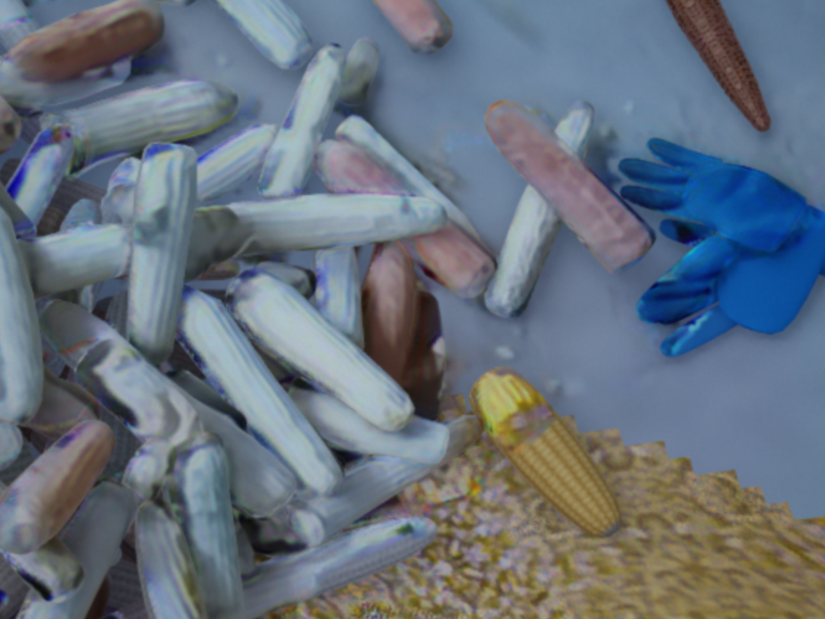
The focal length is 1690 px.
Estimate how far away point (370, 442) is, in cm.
120.1
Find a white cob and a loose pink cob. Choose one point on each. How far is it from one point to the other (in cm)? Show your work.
White cob: at (285, 41), depth ≈ 142.3 cm
Loose pink cob: at (623, 251), depth ≈ 131.6 cm
Gap across the image ≈ 32.6 cm
Depth gap = 142.3 - 131.6 = 10.7 cm
Distance = √(gap across the image² + depth gap²) = √(32.6² + 10.7²) = 34.3 cm
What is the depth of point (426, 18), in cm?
144.2
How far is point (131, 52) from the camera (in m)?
1.414
